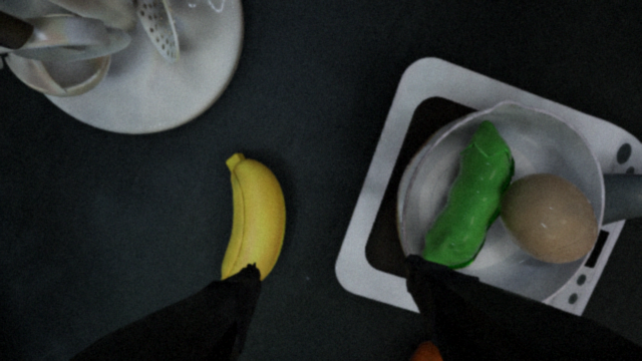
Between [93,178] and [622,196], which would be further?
[93,178]

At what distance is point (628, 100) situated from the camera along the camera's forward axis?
0.267 metres

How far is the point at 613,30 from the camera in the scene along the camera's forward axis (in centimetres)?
25.8

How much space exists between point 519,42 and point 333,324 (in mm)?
238

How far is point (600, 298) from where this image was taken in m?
0.291

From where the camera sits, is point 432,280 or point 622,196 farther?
point 622,196

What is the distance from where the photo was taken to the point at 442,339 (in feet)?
0.391

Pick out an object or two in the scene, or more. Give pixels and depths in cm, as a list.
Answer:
- green toy pea pod [471, 192]: 20.0 cm
- egg [549, 215]: 18.4 cm
- skimmer [172, 47]: 20.6 cm
- utensil [49, 34]: 12.3 cm
- yellow banana [251, 185]: 23.0 cm

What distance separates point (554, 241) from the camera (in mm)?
187

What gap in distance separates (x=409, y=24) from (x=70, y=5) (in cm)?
19.1

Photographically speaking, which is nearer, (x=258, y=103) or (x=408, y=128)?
(x=408, y=128)

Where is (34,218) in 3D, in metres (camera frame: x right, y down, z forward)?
(-0.194, 0.025, 0.254)

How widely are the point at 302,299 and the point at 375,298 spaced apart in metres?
0.060

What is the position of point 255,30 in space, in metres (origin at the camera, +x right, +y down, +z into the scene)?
(-0.043, -0.097, 0.244)

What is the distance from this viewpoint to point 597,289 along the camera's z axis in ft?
0.949

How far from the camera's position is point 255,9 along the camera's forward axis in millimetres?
242

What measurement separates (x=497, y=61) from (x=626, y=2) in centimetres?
9.6

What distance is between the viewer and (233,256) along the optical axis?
236mm
